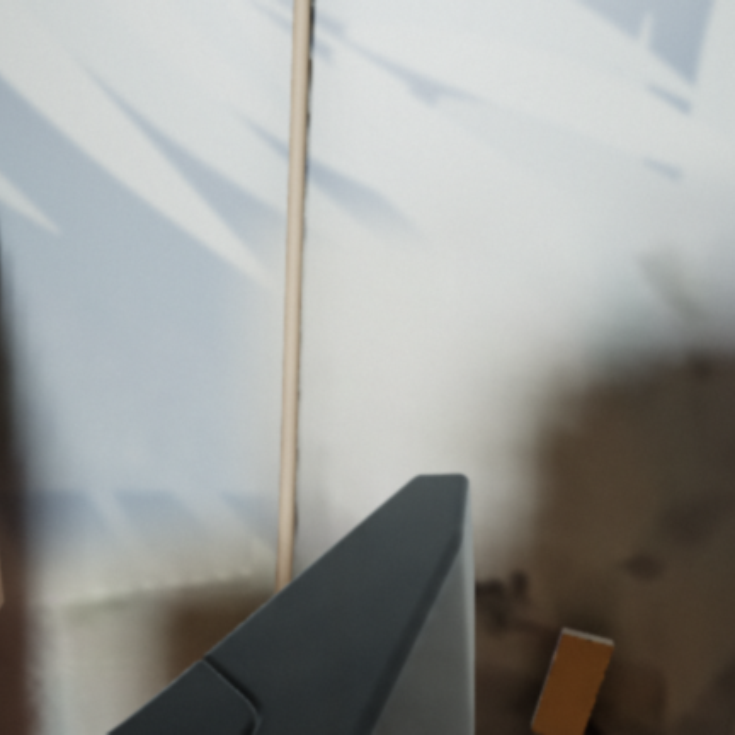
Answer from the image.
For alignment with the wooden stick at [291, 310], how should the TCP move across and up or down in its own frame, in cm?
Left 4.7cm, then down 3.5cm.
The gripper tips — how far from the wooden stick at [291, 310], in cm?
15.3cm.
